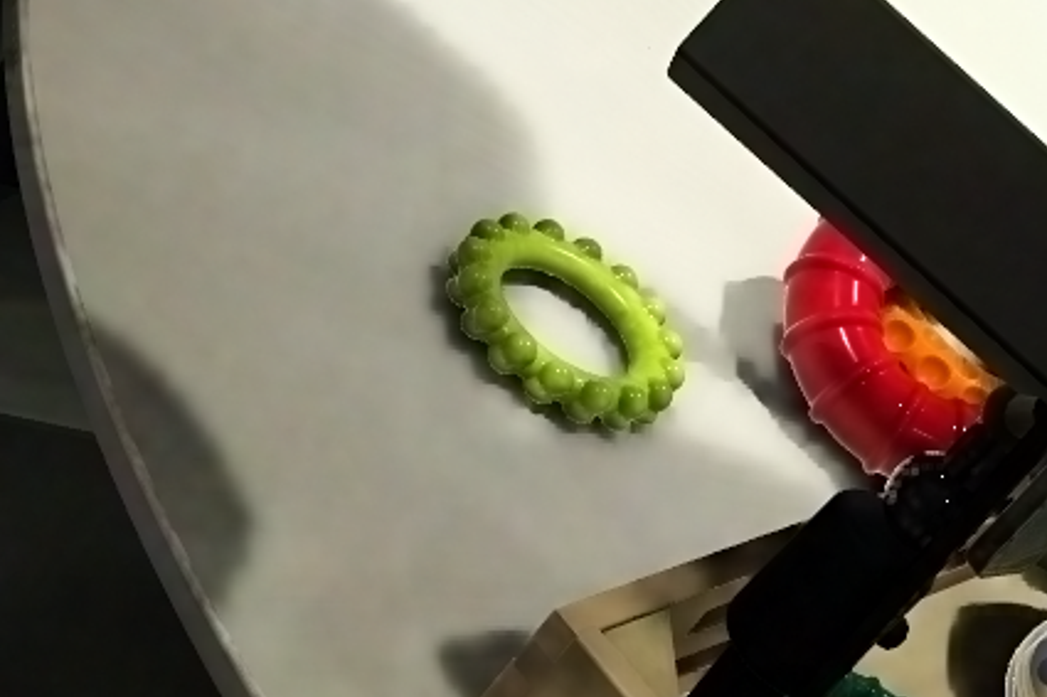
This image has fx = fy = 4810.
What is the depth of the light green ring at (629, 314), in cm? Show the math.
True span ≈ 6.7 cm
Edges: (464, 239), (669, 405)
Span in the image = sqrt((669 - 464)^2 + (405 - 239)^2) = 264 px
Depth = focal length * true span / span in the image = 4810 * 6.7 / 264 = 122.1 cm
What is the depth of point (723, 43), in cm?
78.9
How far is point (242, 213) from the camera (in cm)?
119.8
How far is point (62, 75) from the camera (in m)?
1.196
